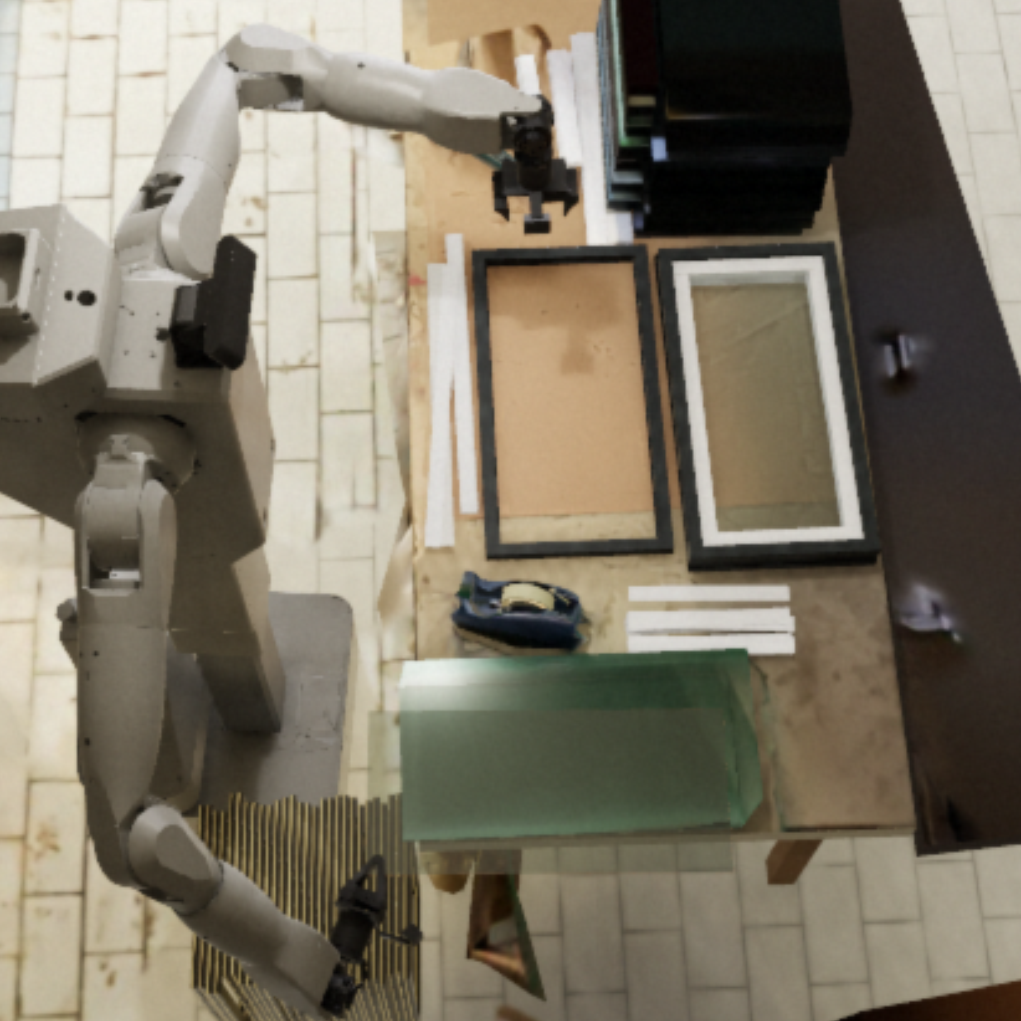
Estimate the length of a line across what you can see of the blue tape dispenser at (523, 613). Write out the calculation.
Physical size ≈ 22.2 cm
Opposite edges: (459, 604), (586, 623)
Apparent size = √((586 - 459)² + (623 - 604)²) = 128 px
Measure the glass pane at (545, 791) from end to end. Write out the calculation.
Physical size ≈ 56.3 cm
Opposite edges: (367, 793), (727, 790)
Apparent size = √((727 - 367)² + (793 - 790)²) = 360 px
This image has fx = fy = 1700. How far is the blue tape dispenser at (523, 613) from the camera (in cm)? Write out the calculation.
Distance from the camera = focal length · physical size / apparent size = 1700 · 22.2 / 128 = 294.8 cm
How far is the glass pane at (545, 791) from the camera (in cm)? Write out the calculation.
Distance from the camera = focal length · physical size / apparent size = 1700 · 56.3 / 360 = 265.9 cm
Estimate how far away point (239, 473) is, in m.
2.357
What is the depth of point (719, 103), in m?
2.817
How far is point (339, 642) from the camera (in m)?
3.498
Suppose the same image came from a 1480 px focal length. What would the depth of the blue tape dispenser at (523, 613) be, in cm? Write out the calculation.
Distance from the camera = focal length · physical size / apparent size = 1480 · 22.2 / 128 = 256.7 cm
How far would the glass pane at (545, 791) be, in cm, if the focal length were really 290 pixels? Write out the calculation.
Distance from the camera = focal length · physical size / apparent size = 290 · 56.3 / 360 = 45.4 cm
